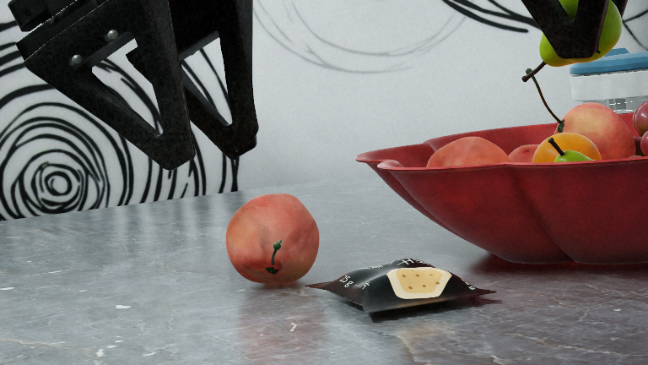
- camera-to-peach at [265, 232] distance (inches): 25.3
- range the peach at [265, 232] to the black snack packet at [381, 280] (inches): 3.4
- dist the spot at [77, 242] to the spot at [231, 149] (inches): 9.3
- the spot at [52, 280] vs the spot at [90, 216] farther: spot at [90, 216]
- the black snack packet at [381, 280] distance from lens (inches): 22.6
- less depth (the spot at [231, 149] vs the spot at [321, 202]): spot at [231, 149]
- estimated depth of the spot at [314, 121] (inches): 47.8
